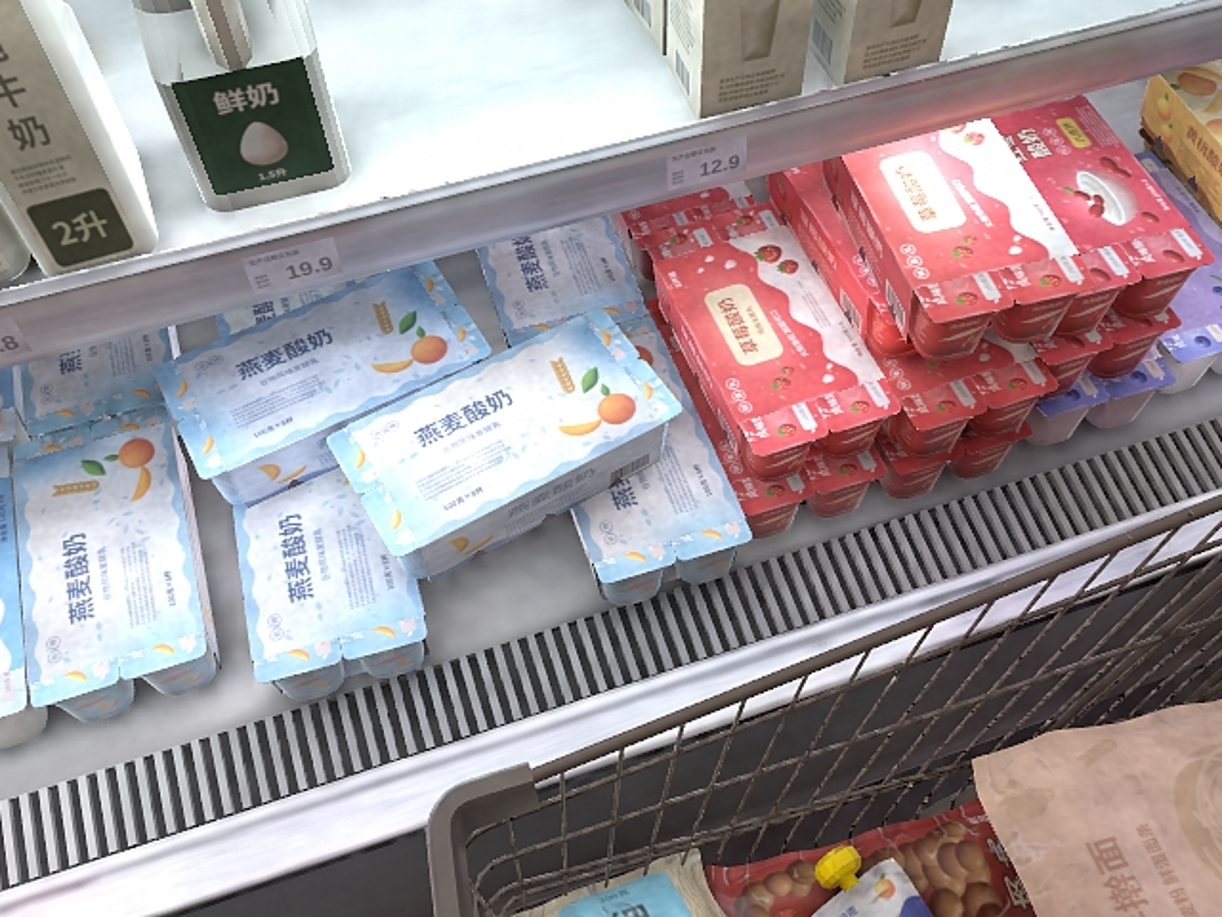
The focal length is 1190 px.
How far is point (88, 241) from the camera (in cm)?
68.5
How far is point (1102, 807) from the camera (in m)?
0.74
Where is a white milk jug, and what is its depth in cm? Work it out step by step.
Pixel: (266, 96)
Edges: (166, 112), (324, 69)
Size in pixels = sqrt((324 - 166)^2 + (112 - 69)^2) = 164 px
Physical size ≈ 9.2 cm
Distance from the camera = focal length * physical size / size in pixels = 1190 * 9.2 / 164 = 66.8 cm
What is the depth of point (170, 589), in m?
0.90
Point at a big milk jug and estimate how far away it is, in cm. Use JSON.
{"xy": [69, 169], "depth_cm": 64.5}
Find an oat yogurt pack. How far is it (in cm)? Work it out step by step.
Pixel: (230, 430)
Edges: (185, 444), (471, 317)
Size in pixels = sqrt((471 - 185)^2 + (444 - 317)^2) = 313 px
Physical size ≈ 24.3 cm
Distance from the camera = focal length * physical size / size in pixels = 1190 * 24.3 / 313 = 92.4 cm
